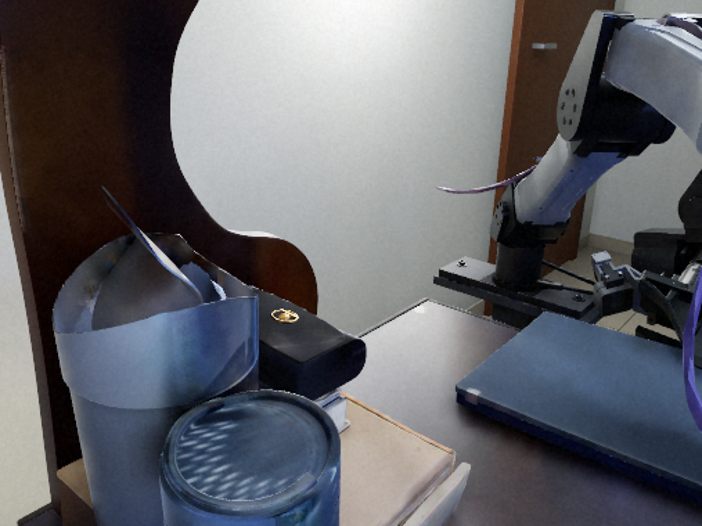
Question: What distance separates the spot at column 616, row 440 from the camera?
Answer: 57.4 centimetres

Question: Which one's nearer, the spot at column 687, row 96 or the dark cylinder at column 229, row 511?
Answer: The dark cylinder at column 229, row 511

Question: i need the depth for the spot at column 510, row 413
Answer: 61.4 centimetres

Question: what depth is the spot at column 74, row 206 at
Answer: 43.4 centimetres

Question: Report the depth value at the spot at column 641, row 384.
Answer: 66.3 centimetres

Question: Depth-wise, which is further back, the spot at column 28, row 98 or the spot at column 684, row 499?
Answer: The spot at column 684, row 499

